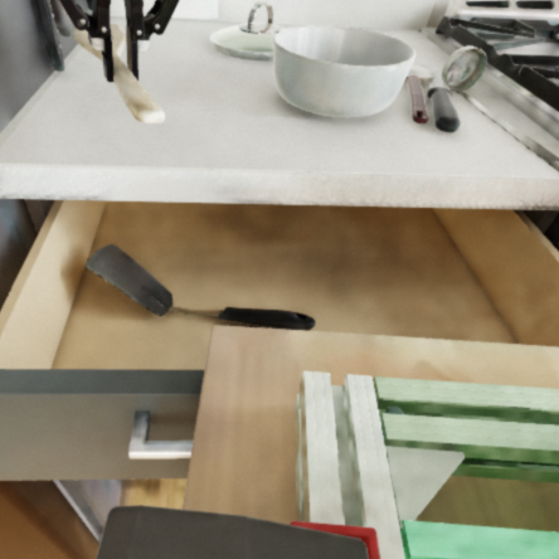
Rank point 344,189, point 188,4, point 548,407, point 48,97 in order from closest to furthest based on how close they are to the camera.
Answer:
point 548,407, point 344,189, point 48,97, point 188,4

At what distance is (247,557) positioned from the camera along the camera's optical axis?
4.82 inches

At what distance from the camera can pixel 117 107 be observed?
525 millimetres

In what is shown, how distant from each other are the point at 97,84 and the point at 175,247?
0.804ft

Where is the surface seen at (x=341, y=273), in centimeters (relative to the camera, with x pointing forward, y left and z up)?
(63.2, -9.1, 0.5)

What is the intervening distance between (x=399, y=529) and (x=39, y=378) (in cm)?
25.7

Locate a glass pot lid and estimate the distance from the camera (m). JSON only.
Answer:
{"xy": [241, 40], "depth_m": 0.723}

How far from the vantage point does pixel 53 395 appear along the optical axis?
27.1cm

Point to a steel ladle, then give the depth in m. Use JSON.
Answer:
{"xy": [465, 61], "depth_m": 0.676}

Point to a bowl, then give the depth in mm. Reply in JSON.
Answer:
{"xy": [340, 61], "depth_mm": 652}

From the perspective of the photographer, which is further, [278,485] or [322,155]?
[322,155]

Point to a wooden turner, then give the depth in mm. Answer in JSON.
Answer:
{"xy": [130, 86], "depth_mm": 402}

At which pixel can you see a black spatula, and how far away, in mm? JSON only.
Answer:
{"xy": [152, 300], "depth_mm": 516}

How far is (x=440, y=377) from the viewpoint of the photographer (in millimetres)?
280

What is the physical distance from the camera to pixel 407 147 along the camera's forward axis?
51.5cm

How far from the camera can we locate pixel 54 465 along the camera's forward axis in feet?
1.129

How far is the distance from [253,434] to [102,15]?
0.398 meters

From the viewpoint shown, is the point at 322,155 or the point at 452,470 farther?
the point at 322,155

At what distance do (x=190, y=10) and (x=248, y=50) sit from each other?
277 millimetres

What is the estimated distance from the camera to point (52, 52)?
562 millimetres

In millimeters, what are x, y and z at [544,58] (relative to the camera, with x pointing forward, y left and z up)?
(712, -397, 329)

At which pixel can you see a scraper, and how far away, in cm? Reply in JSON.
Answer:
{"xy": [416, 87], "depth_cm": 65.2}

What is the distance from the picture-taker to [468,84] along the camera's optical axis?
68.7cm
